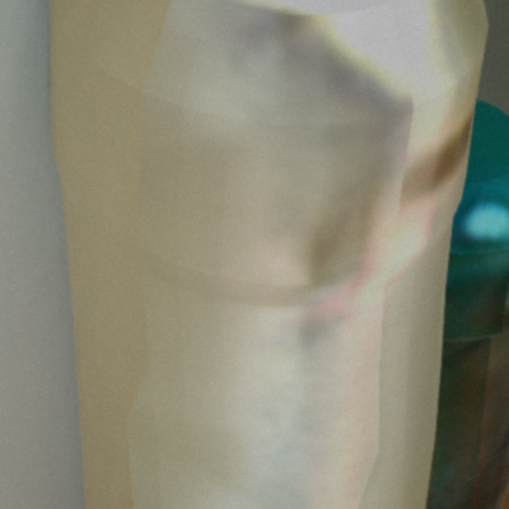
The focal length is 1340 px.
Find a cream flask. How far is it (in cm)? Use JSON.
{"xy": [278, 192], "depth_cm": 19.0}
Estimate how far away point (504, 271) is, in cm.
27.4
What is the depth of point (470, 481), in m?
0.308
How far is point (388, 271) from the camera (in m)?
0.205
